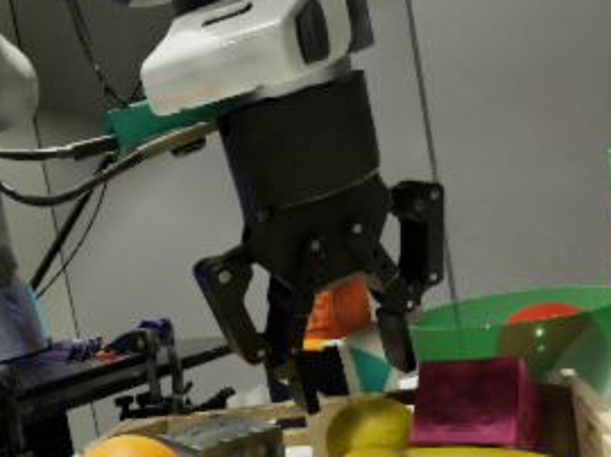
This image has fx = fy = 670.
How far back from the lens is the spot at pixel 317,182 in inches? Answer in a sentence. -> The spot at pixel 317,182 sits 12.7 inches from the camera.
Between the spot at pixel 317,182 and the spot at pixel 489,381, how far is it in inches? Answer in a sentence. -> The straight-line distance between the spot at pixel 489,381 and the spot at pixel 317,182 is 5.8 inches.
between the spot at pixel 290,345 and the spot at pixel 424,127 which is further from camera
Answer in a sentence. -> Depth comparison of the spot at pixel 290,345 and the spot at pixel 424,127: the farther is the spot at pixel 424,127.
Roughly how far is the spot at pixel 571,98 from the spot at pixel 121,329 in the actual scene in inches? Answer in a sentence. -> Measured point to point, the spot at pixel 571,98 and the spot at pixel 121,329 are 53.4 inches apart.
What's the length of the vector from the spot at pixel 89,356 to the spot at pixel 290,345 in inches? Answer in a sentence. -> The real-world distance between the spot at pixel 89,356 and the spot at pixel 290,345 is approximately 21.5 inches.
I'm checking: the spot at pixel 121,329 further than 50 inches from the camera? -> yep
